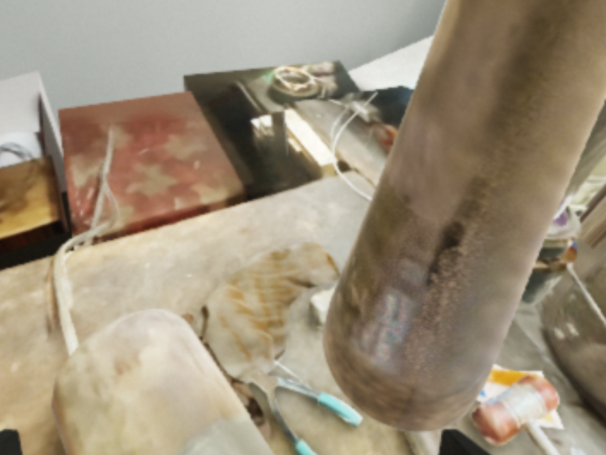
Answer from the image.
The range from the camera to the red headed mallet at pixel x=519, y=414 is 44.2 cm.
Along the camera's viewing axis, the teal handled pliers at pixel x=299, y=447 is 41.1 cm out.
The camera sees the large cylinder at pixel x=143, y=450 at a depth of 27.9 cm.
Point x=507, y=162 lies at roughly 14.9 cm from the camera.
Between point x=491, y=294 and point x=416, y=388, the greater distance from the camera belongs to point x=416, y=388.
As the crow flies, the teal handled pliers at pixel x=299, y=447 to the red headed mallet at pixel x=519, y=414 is 21.4 cm.
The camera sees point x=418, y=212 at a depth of 17.8 cm.
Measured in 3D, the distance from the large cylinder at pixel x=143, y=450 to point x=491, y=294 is 24.3 cm.
